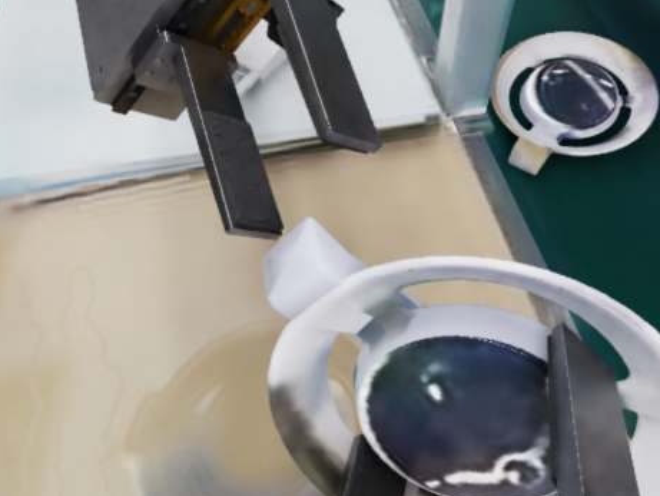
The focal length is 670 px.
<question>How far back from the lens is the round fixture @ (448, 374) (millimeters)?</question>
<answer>211</answer>
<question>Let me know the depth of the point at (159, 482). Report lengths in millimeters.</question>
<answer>397</answer>
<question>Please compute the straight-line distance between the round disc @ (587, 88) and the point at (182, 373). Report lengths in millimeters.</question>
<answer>402</answer>
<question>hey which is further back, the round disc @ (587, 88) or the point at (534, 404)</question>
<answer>round disc @ (587, 88)</answer>
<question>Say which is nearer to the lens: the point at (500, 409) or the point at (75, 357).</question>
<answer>point at (500, 409)</answer>
